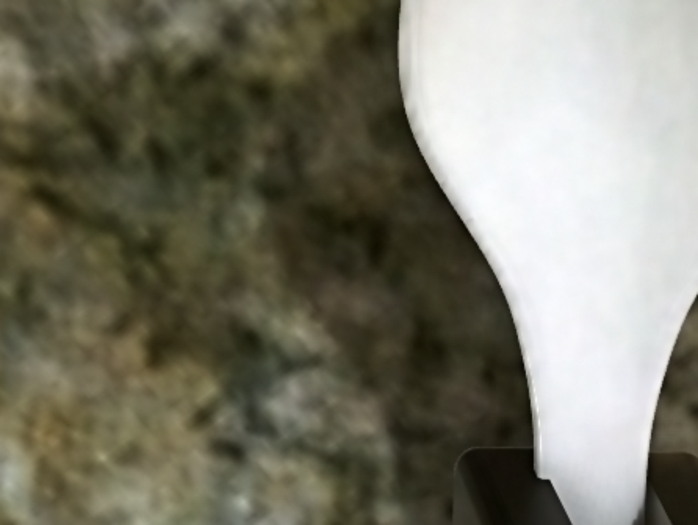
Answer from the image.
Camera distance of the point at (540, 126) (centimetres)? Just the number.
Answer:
16
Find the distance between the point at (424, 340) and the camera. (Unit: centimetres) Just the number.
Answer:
18
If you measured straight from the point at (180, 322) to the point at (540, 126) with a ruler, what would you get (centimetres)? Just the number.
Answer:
4
